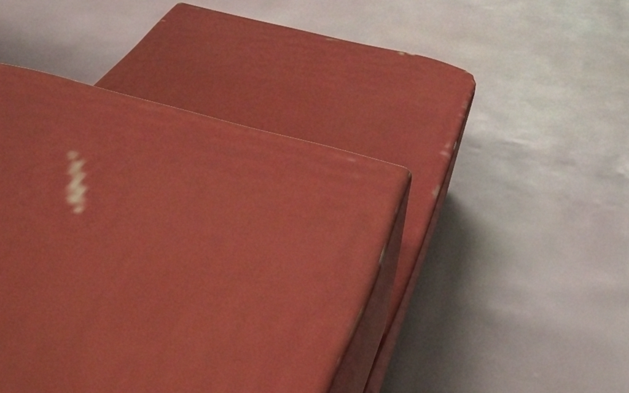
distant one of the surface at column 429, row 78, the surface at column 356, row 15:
The surface at column 356, row 15.
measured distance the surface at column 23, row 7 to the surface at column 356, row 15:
169 mm.
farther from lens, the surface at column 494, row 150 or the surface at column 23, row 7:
The surface at column 23, row 7.
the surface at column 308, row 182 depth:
125 mm.
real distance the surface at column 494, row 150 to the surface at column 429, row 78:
71 mm.
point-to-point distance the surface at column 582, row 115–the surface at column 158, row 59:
185 mm.
